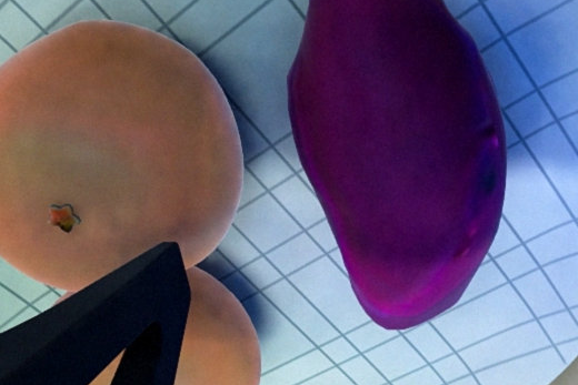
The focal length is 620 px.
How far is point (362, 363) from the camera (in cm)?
24.8
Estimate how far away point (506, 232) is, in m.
0.21
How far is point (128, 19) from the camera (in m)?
0.18
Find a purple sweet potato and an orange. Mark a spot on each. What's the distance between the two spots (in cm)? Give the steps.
Purple sweet potato: at (429, 164), depth ≈ 14.6 cm
Orange: at (156, 161), depth ≈ 14.7 cm
Offset in the image plane ≈ 6.5 cm
Depth offset = 14.7 - 14.6 = 0.1 cm
Straight-line distance = √(offset in the image plane² + depth offset²) = √(6.5² + 0.1²) = 6.5 cm
